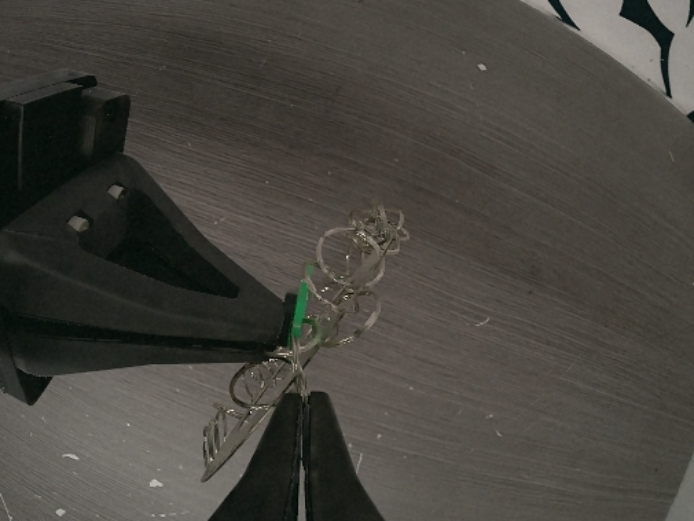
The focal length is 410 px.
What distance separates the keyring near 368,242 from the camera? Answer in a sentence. Its depth is about 14.5 centimetres.
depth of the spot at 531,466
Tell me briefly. 28.6 centimetres, roughly.
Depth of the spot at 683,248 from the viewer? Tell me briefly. Roughly 32.5 centimetres from the viewpoint.
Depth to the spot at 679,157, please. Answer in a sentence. The spot at 679,157 sits about 33.6 centimetres away.
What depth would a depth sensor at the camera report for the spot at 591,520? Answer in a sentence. That's 28.8 centimetres.
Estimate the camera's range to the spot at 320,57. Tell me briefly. About 29.7 centimetres from the camera.
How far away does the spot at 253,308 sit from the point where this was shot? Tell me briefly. Depth: 11.4 centimetres.
